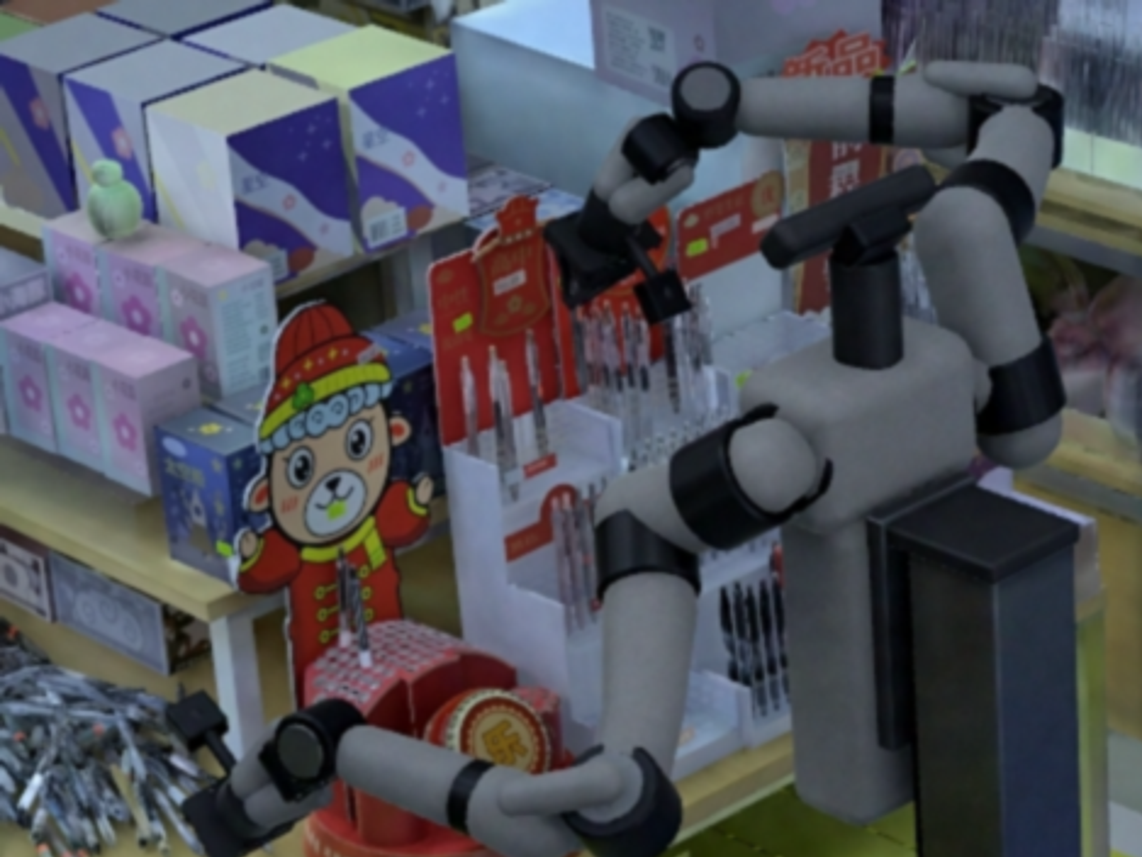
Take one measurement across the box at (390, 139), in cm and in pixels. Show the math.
Physical size: about 21.4 cm
Endpoints: (349, 31), (425, 231)
Size in pixels = sqrt((425 - 349)^2 + (231 - 31)^2) = 214 px
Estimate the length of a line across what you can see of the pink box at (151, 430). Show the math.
Physical size: about 15.1 cm
Endpoints: (140, 338), (159, 493)
Size in pixels = sqrt((159 - 140)^2 + (493 - 338)^2) = 156 px
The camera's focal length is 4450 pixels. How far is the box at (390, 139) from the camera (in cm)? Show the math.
Depth = focal length * physical size / size in pixels = 4450 * 21.4 / 214 = 445.0 cm
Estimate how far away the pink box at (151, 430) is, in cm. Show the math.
Depth = focal length * physical size / size in pixels = 4450 * 15.1 / 156 = 430.7 cm
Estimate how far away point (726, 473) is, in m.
3.62
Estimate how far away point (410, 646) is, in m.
4.18
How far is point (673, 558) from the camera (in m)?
3.67
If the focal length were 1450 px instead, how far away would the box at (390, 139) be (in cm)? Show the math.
Depth = focal length * physical size / size in pixels = 1450 * 21.4 / 214 = 145.0 cm
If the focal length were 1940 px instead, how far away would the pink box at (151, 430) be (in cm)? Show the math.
Depth = focal length * physical size / size in pixels = 1940 * 15.1 / 156 = 187.8 cm
